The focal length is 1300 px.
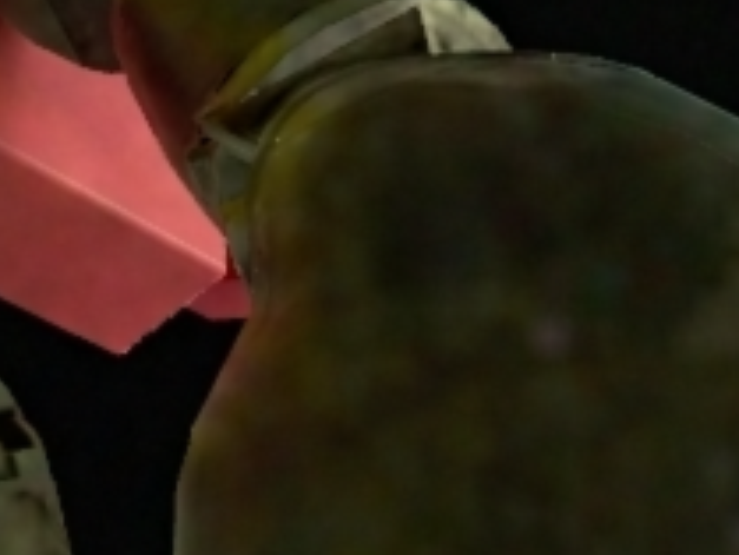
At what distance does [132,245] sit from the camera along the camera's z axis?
12.2 centimetres

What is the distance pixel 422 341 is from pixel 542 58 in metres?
0.025

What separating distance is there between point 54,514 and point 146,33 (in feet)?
0.124

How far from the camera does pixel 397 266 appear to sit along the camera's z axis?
0.201 feet

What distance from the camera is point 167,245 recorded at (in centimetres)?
12.3

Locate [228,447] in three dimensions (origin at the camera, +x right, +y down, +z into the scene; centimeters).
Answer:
(-0.6, 0.7, 5.7)

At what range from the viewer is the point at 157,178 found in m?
0.126

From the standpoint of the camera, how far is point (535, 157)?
6.5 cm

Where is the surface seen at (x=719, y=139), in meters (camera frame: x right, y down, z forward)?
(0.016, -0.007, 0.064)

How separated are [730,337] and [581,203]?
1.1cm

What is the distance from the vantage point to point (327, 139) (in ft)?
0.241

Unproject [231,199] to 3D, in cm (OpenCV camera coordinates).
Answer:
(-0.9, -0.5, 8.4)

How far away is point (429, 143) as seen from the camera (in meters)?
0.069

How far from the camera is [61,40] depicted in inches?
4.35

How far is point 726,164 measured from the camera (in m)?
0.061
